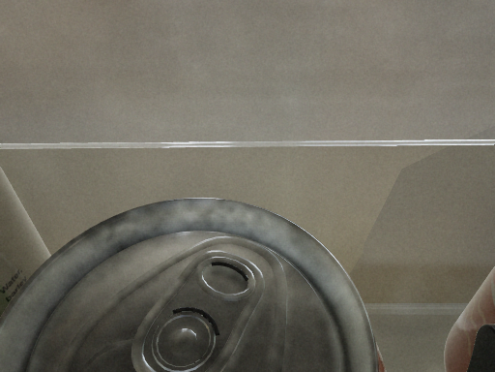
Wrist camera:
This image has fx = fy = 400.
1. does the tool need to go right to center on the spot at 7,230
No
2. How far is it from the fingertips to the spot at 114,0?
The gap is 9.0 cm.
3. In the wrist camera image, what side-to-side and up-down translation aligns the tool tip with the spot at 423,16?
Approximately 5.4 cm right and 5.3 cm up.
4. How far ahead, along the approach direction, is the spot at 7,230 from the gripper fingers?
3.7 cm more.
